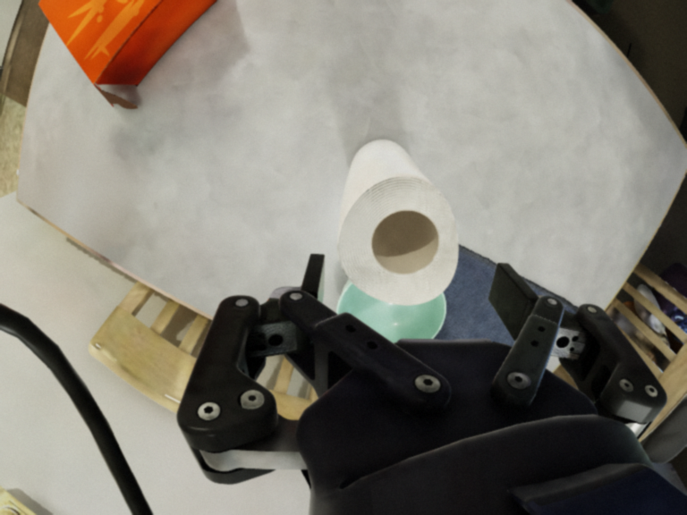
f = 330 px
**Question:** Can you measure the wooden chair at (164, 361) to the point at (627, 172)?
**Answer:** Around 85.8 centimeters, point to point.

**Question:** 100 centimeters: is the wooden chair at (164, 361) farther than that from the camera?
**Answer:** nope

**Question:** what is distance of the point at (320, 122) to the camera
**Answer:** It's about 40.7 centimeters away.

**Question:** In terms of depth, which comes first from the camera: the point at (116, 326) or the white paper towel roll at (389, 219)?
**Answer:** The white paper towel roll at (389, 219) is closer.

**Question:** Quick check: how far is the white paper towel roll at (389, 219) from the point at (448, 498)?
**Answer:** About 26.5 centimeters apart.

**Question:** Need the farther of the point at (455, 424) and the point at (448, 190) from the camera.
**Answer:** Looks like the point at (448, 190).

